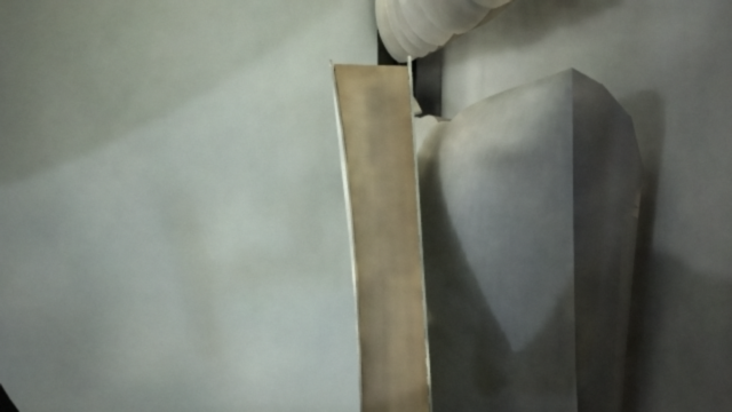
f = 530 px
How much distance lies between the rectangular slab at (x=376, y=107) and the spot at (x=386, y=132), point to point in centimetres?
1.1 cm
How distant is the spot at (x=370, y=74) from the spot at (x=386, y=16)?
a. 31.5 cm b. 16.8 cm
a.
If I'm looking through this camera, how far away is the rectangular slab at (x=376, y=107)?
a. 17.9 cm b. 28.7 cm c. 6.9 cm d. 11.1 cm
a.
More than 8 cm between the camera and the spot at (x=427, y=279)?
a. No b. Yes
b.
